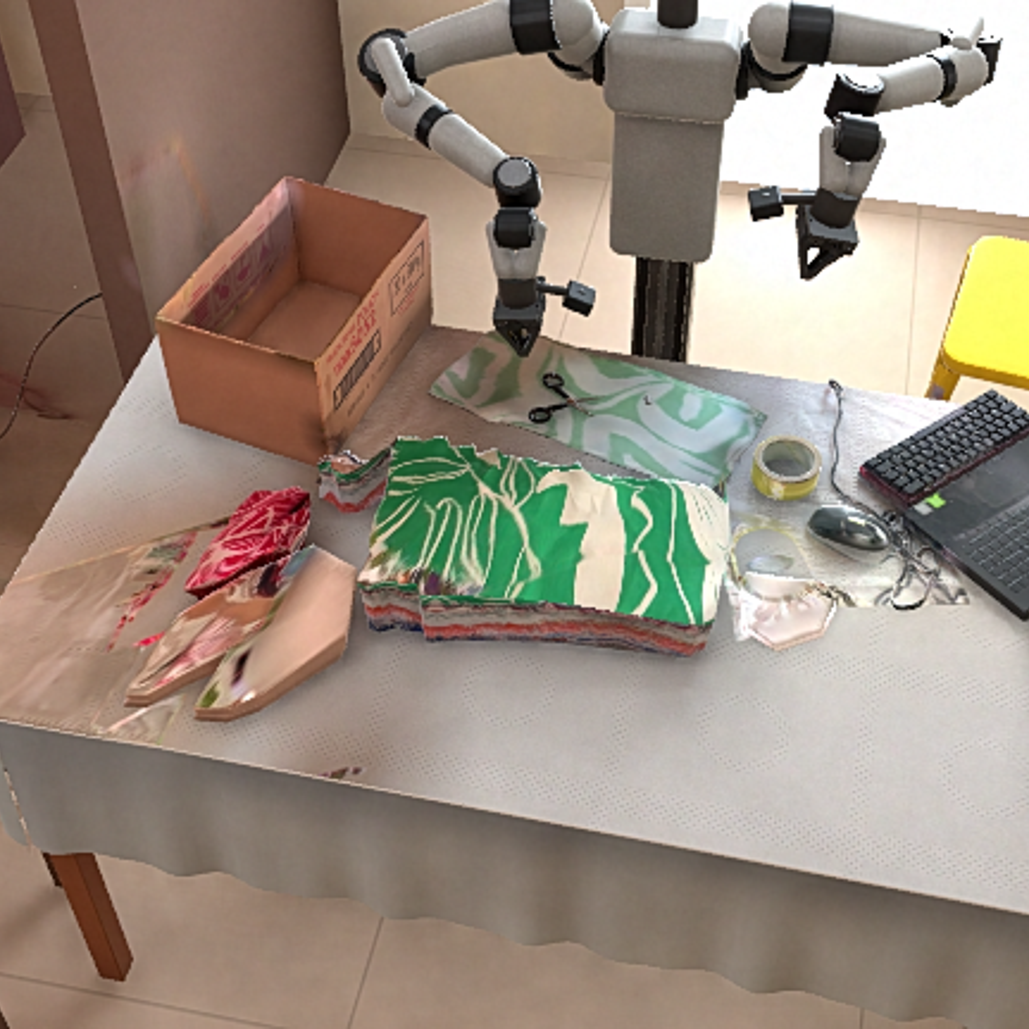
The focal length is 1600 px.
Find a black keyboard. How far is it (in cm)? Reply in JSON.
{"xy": [937, 458], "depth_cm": 243.3}
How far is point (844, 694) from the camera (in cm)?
216.5
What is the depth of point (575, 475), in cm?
228.4
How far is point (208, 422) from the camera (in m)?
2.492
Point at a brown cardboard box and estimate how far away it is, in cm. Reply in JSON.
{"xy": [291, 348], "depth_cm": 263.8}
